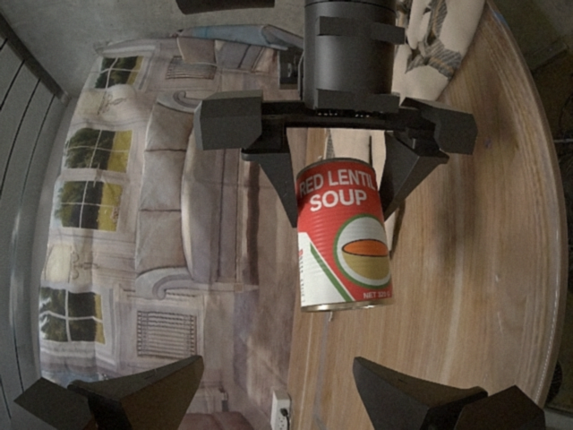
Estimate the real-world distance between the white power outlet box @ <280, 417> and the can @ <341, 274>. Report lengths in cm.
about 78.4 cm
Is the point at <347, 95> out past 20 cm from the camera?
no
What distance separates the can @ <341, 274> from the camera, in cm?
about 15.4 cm
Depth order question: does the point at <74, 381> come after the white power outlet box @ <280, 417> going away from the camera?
no
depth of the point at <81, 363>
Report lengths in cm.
about 58.1 cm
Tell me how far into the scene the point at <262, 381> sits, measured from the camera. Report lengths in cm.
about 73.0 cm
